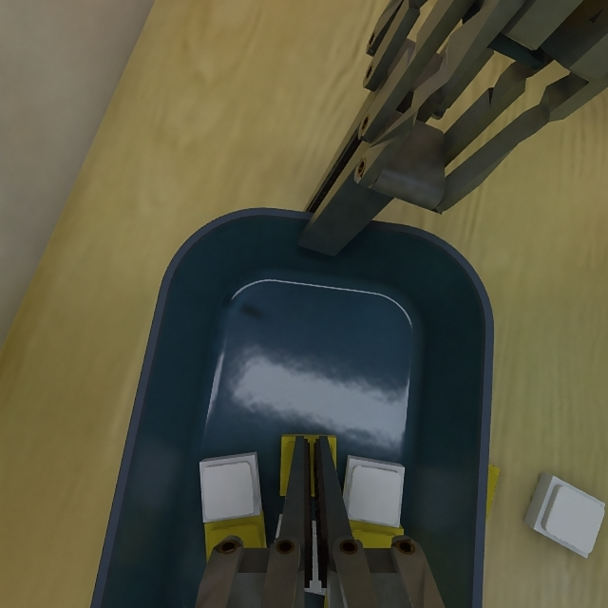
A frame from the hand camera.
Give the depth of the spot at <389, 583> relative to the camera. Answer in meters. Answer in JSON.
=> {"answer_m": 0.115}
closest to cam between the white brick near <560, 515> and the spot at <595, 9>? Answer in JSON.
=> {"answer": "spot at <595, 9>"}
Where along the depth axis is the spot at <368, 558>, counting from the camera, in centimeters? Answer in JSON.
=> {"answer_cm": 12.0}
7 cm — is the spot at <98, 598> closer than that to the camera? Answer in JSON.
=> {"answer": false}
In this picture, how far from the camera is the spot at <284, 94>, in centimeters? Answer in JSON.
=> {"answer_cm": 27.0}
